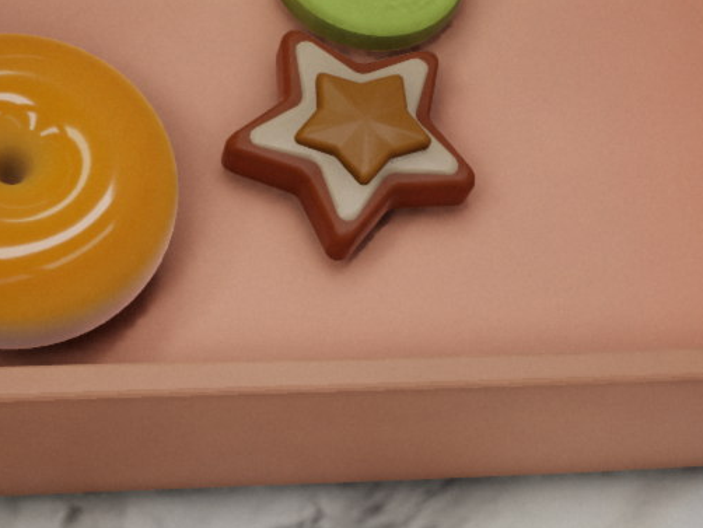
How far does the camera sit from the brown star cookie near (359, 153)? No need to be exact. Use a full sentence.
Looking through the camera, the brown star cookie near (359, 153) is about 40 cm away.
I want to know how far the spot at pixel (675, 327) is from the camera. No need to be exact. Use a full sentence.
Relative to the camera, the spot at pixel (675, 327) sits at a depth of 41 cm.
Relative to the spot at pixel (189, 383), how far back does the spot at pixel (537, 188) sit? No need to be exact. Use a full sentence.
The depth gap between the spot at pixel (189, 383) and the farther spot at pixel (537, 188) is 6 cm.
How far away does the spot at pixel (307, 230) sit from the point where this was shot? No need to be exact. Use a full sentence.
By my estimate, the spot at pixel (307, 230) is 40 cm from the camera.
